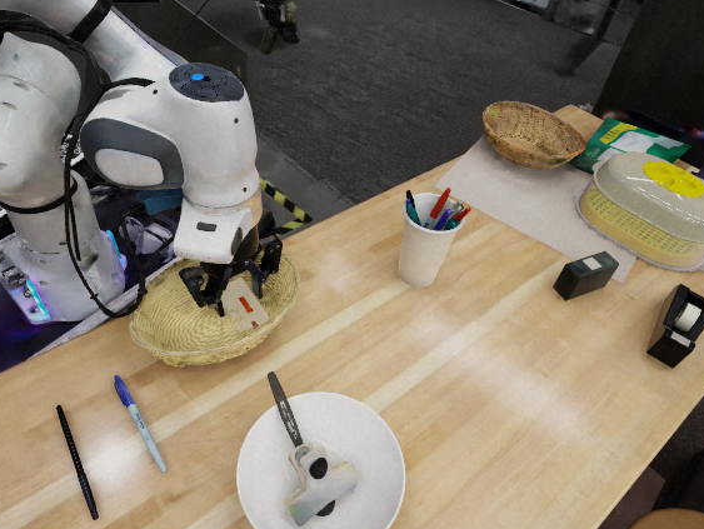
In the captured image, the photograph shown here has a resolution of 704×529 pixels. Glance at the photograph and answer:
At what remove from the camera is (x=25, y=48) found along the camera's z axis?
632mm

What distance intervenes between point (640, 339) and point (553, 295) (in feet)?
0.46

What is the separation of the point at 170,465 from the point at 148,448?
0.03m

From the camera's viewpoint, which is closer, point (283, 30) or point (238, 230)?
point (238, 230)

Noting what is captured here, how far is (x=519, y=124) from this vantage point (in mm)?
1197

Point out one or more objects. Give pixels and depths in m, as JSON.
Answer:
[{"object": "white packet", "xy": [241, 307], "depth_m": 0.754}, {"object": "yellow container", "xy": [614, 219], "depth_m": 0.950}, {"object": "clip", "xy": [315, 492], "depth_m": 0.551}, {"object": "black tape dispenser", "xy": [695, 310], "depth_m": 0.776}, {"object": "container lid", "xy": [653, 196], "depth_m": 0.895}, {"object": "wicker basket", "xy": [517, 116], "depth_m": 1.194}]

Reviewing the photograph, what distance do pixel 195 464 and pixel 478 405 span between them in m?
0.36

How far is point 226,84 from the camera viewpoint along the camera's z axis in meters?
0.50

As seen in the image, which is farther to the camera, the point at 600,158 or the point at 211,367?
the point at 600,158

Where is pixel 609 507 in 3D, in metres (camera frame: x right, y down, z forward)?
(0.304, 0.286, 0.624)

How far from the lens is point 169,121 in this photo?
0.50 m

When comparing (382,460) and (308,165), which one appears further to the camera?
(308,165)

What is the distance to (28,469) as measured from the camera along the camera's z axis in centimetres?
57.9

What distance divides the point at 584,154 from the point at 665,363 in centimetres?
49.8

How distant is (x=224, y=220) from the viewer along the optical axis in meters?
0.57

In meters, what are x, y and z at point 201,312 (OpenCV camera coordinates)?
(-0.216, 0.068, 0.747)

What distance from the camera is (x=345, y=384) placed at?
2.295 feet

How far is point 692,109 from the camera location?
1536mm
